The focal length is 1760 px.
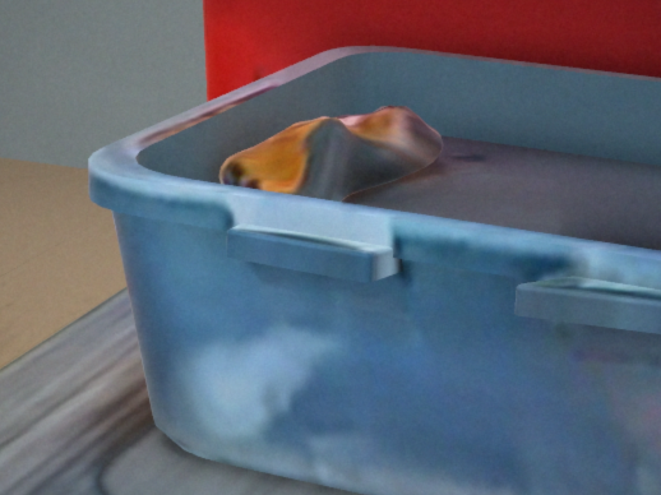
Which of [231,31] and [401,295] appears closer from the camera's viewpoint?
[401,295]

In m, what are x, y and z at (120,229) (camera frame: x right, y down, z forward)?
(-0.032, -0.003, 0.266)

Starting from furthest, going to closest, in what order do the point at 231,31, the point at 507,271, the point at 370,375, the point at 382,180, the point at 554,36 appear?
the point at 231,31
the point at 554,36
the point at 382,180
the point at 370,375
the point at 507,271

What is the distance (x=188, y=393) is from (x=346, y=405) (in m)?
0.028

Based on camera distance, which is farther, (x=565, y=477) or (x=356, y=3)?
(x=356, y=3)

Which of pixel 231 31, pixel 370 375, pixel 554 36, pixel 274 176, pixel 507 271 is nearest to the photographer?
pixel 507 271

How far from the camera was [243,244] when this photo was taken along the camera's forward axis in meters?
0.247

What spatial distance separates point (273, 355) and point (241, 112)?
5.8 cm

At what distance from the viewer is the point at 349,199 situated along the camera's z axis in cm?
30.9

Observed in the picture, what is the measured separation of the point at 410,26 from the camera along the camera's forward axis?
36.0cm

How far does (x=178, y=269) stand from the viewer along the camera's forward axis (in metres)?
0.262

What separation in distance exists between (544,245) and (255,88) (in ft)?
0.323

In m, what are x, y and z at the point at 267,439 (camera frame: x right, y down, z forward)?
(-0.010, 0.030, 0.275)

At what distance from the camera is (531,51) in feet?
1.158

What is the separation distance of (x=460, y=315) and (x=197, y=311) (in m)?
0.043

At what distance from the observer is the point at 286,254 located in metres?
0.244

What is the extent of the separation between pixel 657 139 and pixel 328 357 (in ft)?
0.355

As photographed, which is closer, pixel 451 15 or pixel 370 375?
pixel 370 375

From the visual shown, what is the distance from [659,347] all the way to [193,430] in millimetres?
81

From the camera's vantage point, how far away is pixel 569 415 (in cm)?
24.8

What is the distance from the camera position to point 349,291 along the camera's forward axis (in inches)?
9.90

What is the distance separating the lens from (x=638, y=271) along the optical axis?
0.229 metres

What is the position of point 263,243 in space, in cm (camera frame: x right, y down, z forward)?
(-0.9, -0.1, 24.5)
